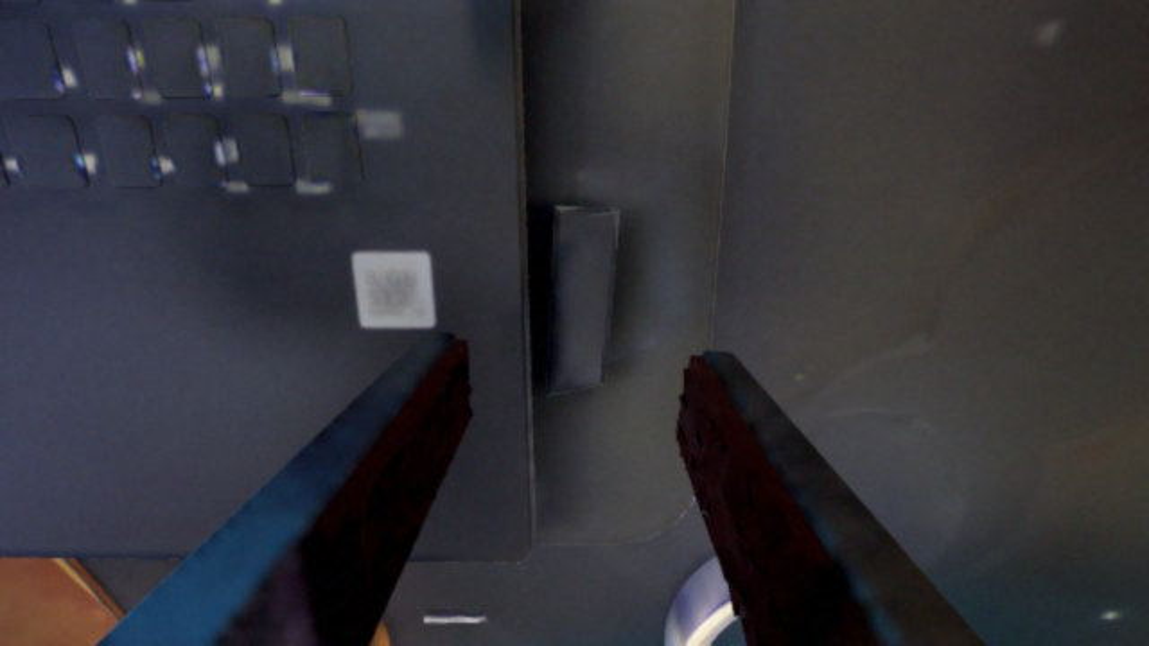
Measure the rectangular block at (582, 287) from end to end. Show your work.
Actual size ≈ 4.8 cm
Opposite edges: (577, 389), (587, 208)
Size in the image = √((587 - 577)² + (389 - 208)²) = 181 px
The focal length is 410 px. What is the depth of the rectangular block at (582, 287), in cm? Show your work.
Distance = focal length × actual size / size in the image = 410 × 4.8 / 181 = 10.9 cm
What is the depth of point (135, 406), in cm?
10.9
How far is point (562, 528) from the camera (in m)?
0.13
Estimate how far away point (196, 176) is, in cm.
9.5
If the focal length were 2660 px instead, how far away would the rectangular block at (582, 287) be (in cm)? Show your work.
Distance = focal length × actual size / size in the image = 2660 × 4.8 / 181 = 70.5 cm
